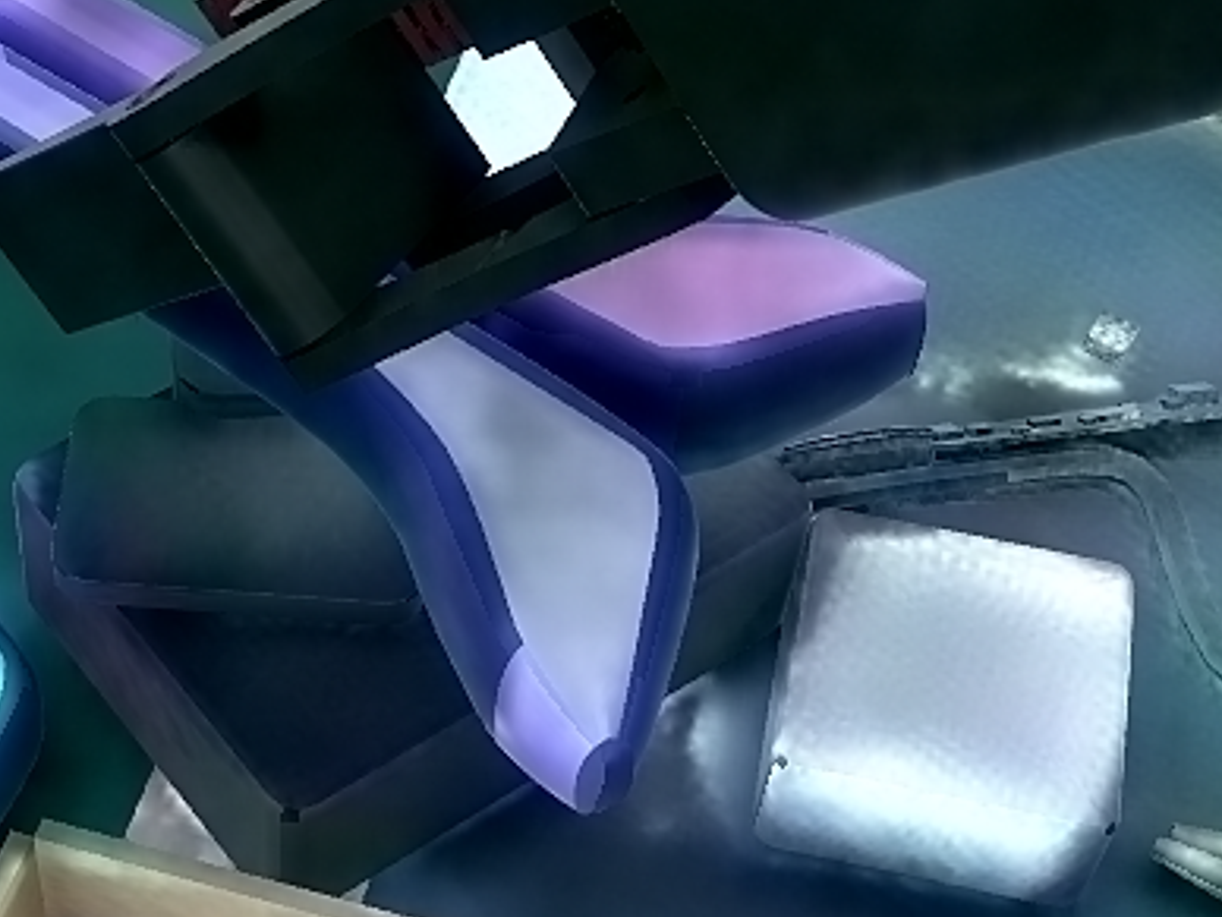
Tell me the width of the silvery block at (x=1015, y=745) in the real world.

5.5 cm.

